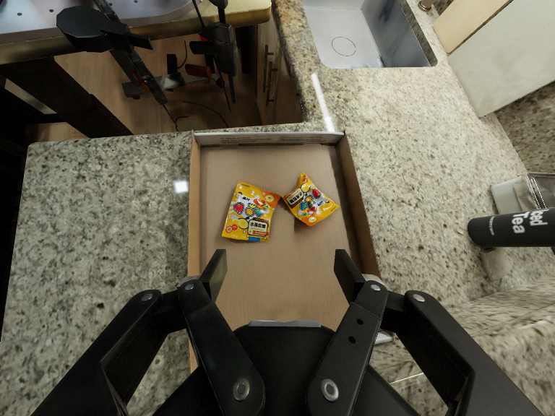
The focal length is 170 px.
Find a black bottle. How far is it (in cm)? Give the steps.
Pixel: (483, 230)
Endpoints: (511, 213), (511, 246)
Apparent size = 246 - 213 = 33 px
Physical size ≈ 6.9 cm
Depth = focal length · physical size / apparent size = 170 · 6.9 / 33 = 35.5 cm
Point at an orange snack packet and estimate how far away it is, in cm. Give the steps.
Pixel: (249, 222)
Endpoints: (244, 239), (259, 187)
Apparent size = √((259 - 244)² + (239 - 187)²) = 54 px
Physical size ≈ 10.5 cm
Depth = focal length · physical size / apparent size = 170 · 10.5 / 54 = 33.1 cm
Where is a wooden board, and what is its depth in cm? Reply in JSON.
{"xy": [456, 32], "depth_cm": 52.9}
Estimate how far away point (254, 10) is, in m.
0.338
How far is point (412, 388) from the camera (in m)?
0.199
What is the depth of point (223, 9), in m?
0.297
